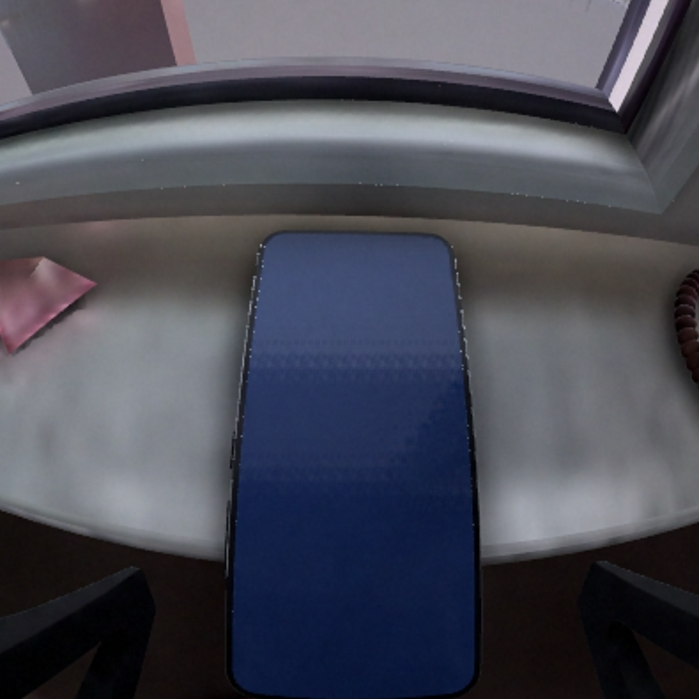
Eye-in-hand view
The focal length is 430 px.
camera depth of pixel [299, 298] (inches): 6
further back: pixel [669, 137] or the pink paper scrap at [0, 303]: pink paper scrap at [0, 303]
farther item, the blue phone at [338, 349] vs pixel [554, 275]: pixel [554, 275]
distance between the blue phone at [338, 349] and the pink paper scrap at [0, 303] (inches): 6
